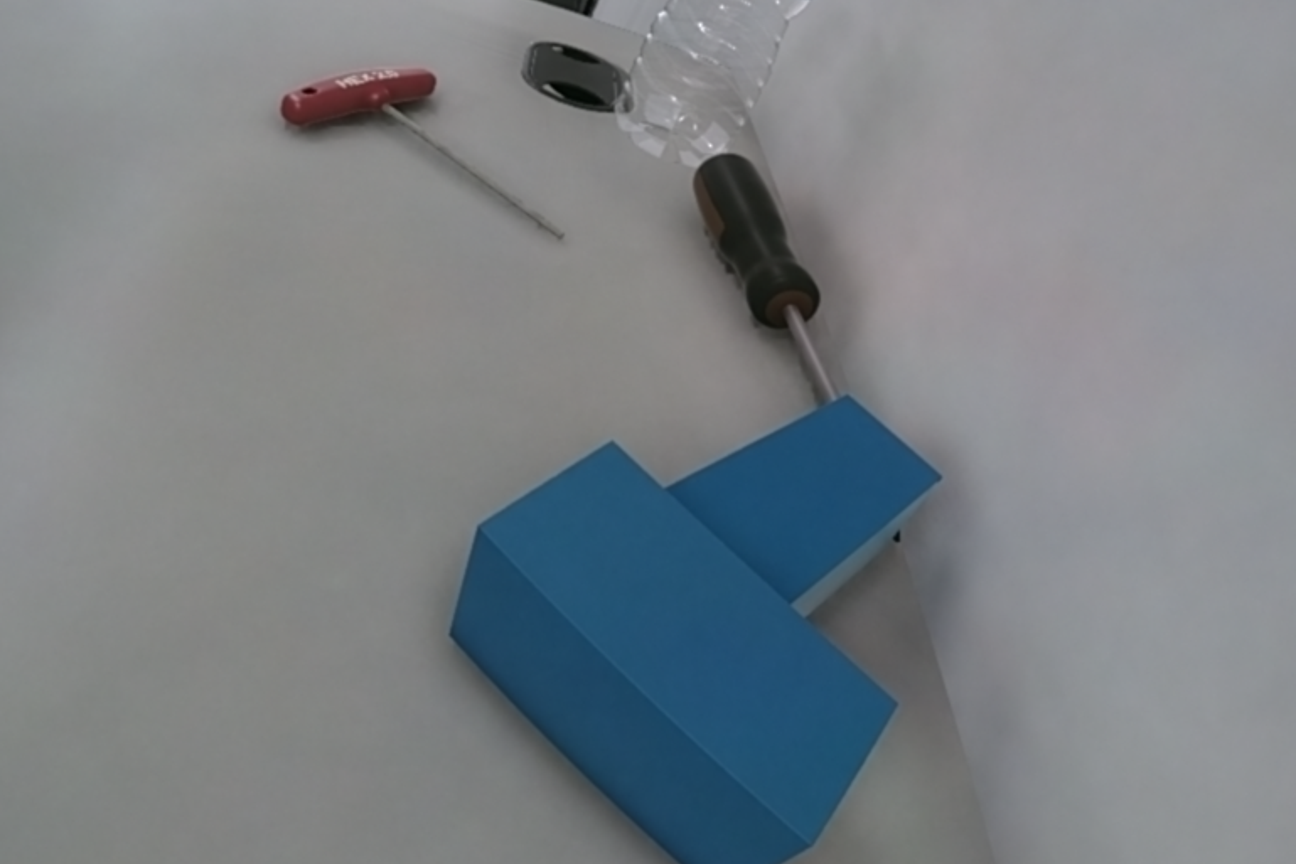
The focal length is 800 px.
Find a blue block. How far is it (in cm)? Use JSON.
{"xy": [641, 691], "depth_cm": 13.0}
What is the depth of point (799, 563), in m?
0.173
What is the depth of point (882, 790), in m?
0.188
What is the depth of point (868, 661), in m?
0.215
